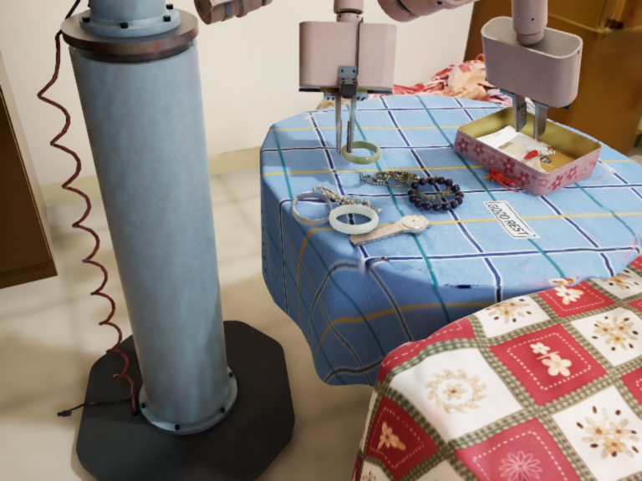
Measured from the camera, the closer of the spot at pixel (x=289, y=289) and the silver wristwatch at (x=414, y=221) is the silver wristwatch at (x=414, y=221).
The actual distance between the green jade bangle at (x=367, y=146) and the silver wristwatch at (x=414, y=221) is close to 17.8 centimeters.
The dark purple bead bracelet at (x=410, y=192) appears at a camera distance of 91.0 centimeters.
